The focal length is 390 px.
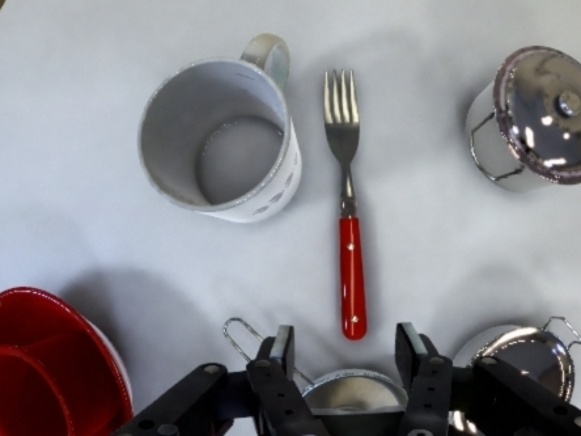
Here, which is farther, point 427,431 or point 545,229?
point 545,229

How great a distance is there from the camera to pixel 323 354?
0.270 metres

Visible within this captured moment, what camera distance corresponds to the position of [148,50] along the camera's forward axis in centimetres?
29.9

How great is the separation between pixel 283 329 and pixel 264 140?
15.1cm

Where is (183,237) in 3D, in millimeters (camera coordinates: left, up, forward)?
(80, -15, 284)

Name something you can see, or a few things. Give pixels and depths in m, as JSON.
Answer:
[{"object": "silver lid", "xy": [542, 113], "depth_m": 0.190}, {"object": "utensil", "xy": [348, 235], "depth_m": 0.262}, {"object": "red mug", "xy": [35, 397], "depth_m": 0.253}, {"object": "white mug", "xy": [215, 136], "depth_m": 0.281}, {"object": "silver pot", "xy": [483, 132], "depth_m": 0.234}]

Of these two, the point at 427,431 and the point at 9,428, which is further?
the point at 9,428

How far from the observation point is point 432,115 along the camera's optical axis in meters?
0.275

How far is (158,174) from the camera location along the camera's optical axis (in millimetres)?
201

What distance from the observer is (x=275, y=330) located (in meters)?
0.274

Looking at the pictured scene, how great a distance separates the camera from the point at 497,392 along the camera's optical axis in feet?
0.354

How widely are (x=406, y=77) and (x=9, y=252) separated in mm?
380

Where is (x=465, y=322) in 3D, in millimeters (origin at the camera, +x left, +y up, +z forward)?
(-128, -80, 262)

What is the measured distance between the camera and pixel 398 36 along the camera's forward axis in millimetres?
281

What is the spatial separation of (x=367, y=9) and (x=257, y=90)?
14.3 cm

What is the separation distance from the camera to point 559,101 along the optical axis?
0.185 meters

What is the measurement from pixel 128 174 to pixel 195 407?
0.746 ft
